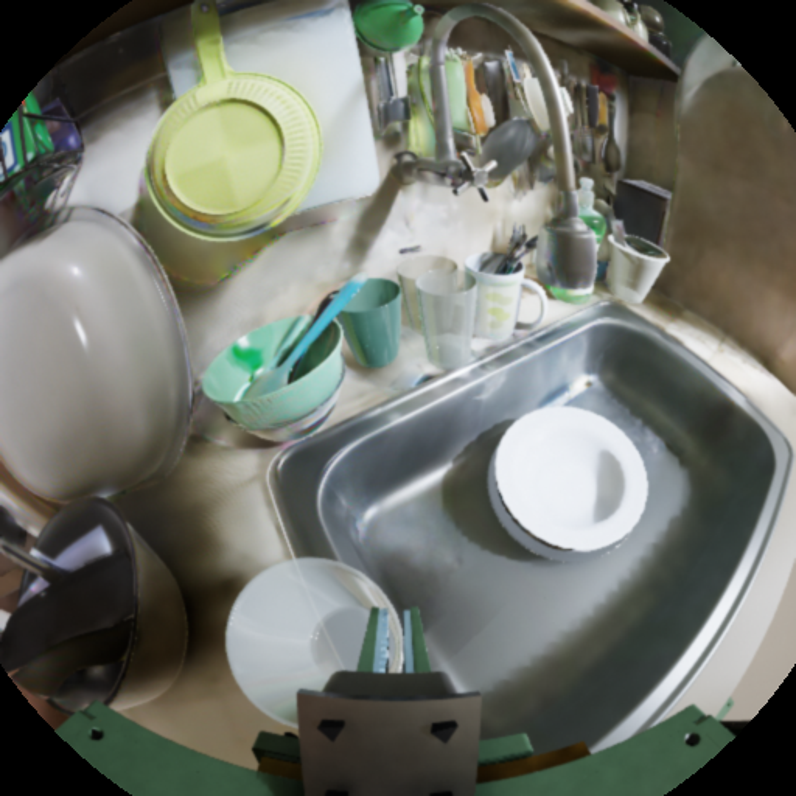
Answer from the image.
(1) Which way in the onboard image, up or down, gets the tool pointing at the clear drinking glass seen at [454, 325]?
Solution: Up
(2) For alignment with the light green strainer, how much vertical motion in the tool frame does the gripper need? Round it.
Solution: 0.32m up
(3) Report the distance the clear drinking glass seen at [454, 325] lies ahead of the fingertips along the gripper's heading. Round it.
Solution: Roughly 0.22m
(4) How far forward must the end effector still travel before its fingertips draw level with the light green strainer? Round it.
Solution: Roughly 0.04m
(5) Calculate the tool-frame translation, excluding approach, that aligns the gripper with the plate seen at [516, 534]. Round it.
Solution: 0.14m to the right and 0.04m down
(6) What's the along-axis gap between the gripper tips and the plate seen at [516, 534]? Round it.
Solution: Roughly 0.22m
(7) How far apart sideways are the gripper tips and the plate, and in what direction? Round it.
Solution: 0.14m to the right
